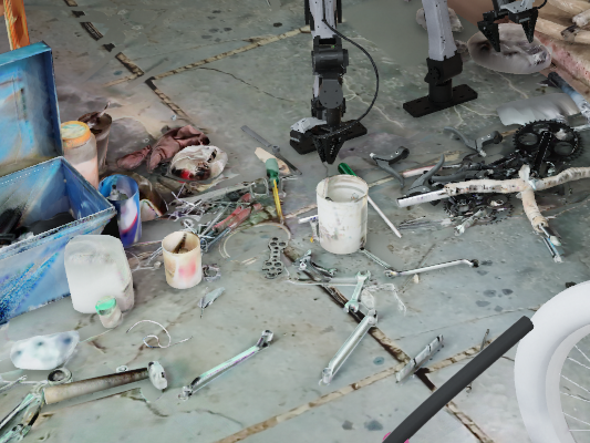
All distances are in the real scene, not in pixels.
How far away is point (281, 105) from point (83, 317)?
1.00 metres

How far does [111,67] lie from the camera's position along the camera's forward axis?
15.925ft

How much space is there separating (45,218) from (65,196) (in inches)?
2.85

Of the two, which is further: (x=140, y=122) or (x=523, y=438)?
(x=140, y=122)

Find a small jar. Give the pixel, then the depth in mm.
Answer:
[104,309], 3827 mm

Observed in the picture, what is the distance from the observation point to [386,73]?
15.555 feet

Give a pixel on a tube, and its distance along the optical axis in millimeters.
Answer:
[587,107], 4489 millimeters

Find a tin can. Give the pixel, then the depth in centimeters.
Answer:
(341, 234), 401.3 centimeters

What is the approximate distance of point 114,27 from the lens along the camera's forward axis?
16.567 ft

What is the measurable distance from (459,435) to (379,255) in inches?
25.82

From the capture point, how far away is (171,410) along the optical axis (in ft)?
11.89

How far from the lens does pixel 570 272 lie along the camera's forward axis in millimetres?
3945

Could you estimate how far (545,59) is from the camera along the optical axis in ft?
15.09

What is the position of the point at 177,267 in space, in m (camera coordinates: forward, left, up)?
(3.935, 0.269, -0.105)

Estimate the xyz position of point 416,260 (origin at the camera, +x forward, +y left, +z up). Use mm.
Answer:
(4016, -285, -92)

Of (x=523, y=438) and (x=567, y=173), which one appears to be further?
(x=567, y=173)

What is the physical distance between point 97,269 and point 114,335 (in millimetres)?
151

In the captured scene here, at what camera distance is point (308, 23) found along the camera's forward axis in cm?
423.8

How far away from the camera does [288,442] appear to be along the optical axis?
11.556 ft

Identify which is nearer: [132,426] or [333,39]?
[132,426]
